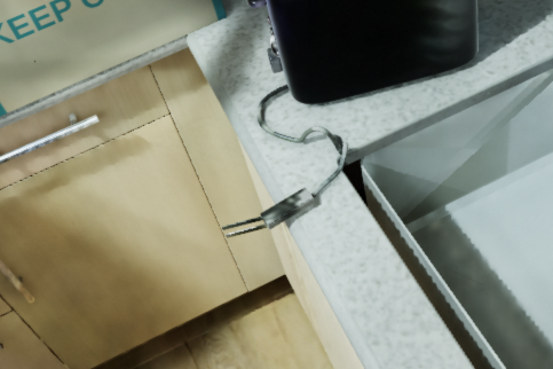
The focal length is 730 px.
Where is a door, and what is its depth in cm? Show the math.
Location: (147, 253)
Opposite edges: (3, 297), (210, 205)
Span in pixels = √((210 - 3)² + (297 - 205)²) = 227 px
Actual span ≈ 41.3 cm
Depth = focal length · actual span / span in pixels = 730 · 41.3 / 227 = 132.8 cm
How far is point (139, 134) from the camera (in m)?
1.222
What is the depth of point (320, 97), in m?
0.925
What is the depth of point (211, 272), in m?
1.539
